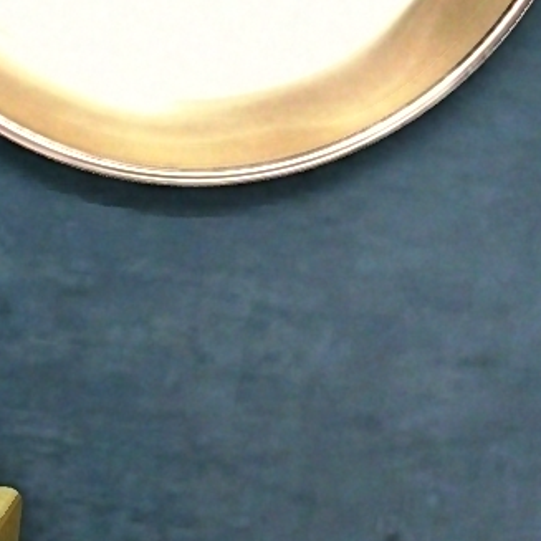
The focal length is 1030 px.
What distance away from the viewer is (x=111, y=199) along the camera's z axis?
19.6 centimetres

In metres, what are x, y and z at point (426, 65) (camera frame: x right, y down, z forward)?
(0.028, -0.036, 0.190)

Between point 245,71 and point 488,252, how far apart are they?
58 millimetres

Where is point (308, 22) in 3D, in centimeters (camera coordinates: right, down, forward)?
(0.7, -4.6, 19.5)

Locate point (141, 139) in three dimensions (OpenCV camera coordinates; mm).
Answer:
(-24, -24, 188)

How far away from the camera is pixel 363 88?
0.193 m

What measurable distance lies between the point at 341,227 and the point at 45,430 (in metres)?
0.070

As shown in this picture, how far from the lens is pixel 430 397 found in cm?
20.5

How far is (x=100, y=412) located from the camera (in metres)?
0.199

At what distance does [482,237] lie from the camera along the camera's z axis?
20.3 cm

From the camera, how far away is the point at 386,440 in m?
0.205

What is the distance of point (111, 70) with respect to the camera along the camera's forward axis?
0.631ft

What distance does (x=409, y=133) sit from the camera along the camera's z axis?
0.201 meters

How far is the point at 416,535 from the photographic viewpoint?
0.678ft

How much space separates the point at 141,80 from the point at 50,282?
0.137ft
